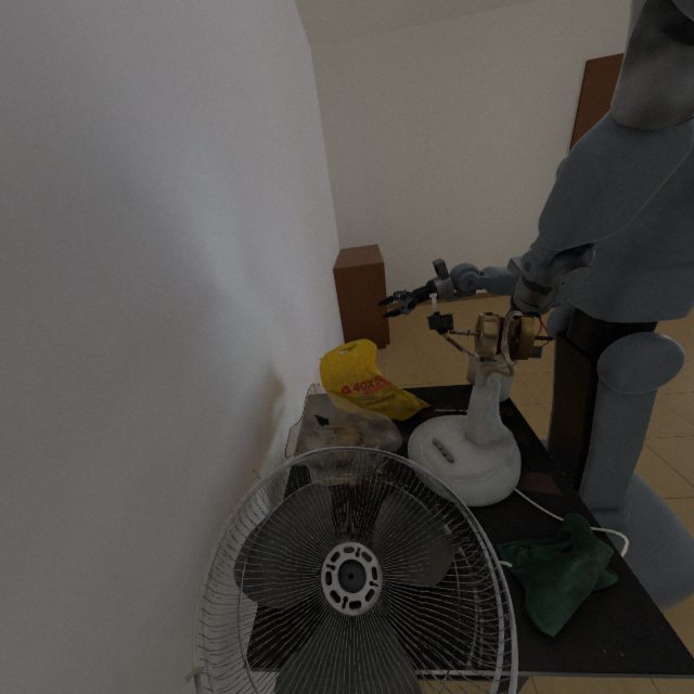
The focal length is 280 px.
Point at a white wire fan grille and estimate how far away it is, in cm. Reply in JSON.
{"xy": [358, 598], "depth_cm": 40.7}
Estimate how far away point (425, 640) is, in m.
0.396
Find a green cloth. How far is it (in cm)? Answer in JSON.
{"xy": [555, 570], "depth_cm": 39.9}
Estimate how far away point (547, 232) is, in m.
0.430
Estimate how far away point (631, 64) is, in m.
0.261
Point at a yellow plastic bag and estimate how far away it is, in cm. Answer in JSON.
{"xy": [354, 378], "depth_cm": 77.7}
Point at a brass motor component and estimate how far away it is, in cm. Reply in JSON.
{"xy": [524, 328], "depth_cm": 46.1}
